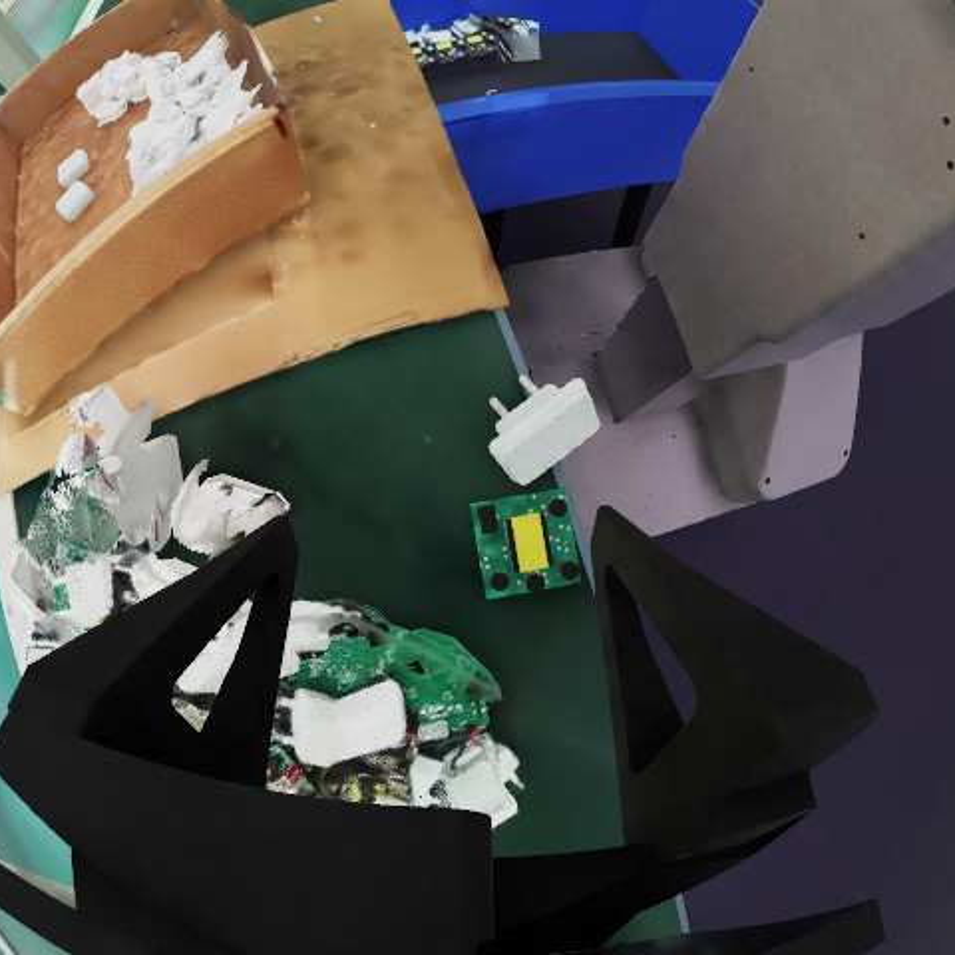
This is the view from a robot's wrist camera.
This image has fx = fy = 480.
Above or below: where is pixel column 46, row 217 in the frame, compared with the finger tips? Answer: Above.
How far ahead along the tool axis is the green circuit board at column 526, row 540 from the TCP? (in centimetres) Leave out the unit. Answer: 6.3
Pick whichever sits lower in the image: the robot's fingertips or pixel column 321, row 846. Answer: Pixel column 321, row 846.
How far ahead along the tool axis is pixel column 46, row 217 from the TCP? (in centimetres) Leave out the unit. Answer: 24.2
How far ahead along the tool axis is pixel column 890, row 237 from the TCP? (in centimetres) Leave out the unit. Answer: 11.4
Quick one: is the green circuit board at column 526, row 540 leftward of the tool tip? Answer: Nope.
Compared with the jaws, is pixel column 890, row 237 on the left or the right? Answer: right
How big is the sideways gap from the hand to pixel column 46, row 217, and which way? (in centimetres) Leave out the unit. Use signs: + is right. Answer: -34.7
